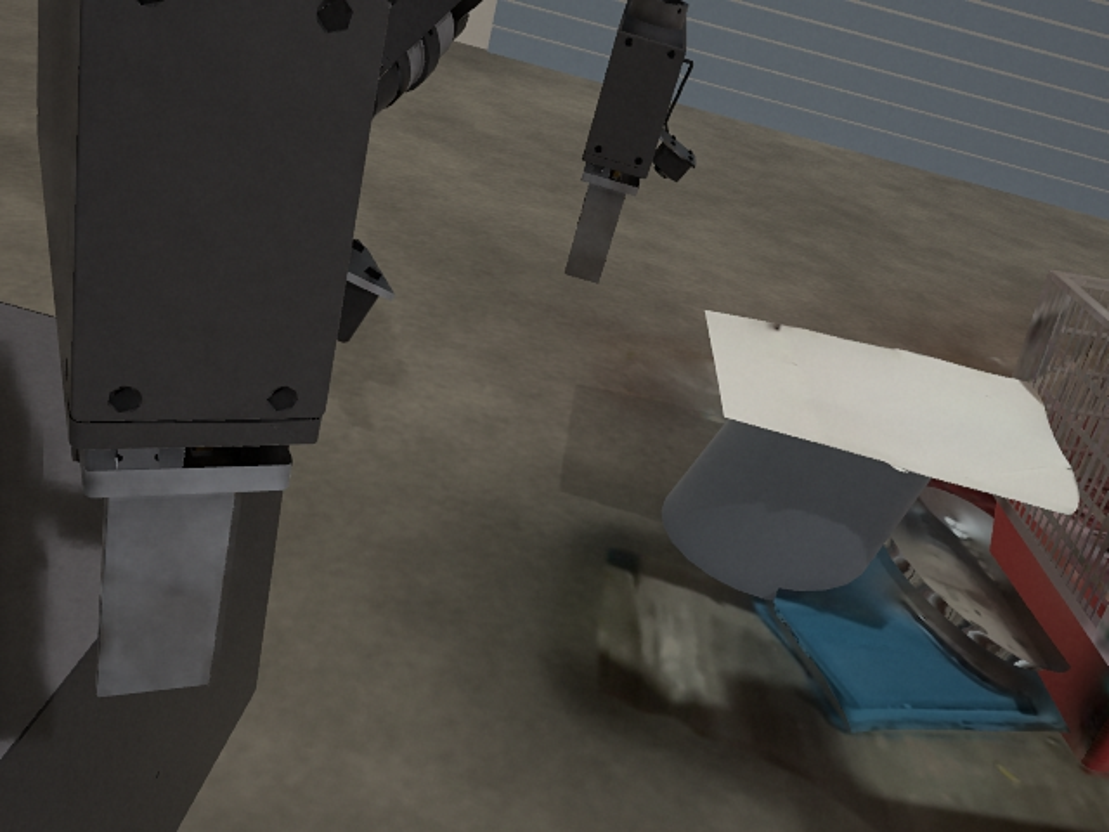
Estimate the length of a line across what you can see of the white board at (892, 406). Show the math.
True size ≈ 32.6 cm
Edges: (714, 360), (1061, 451)
Size in pixels = √((1061 - 714)² + (451 - 360)²) = 359 px
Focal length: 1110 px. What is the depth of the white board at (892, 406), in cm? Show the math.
Depth = focal length × true size / size in pixels = 1110 × 32.6 / 359 = 100.8 cm
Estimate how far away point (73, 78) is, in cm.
16.8
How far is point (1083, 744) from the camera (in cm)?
107.0
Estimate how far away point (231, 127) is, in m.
0.170
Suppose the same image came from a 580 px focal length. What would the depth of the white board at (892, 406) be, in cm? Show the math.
Depth = focal length × true size / size in pixels = 580 × 32.6 / 359 = 52.7 cm
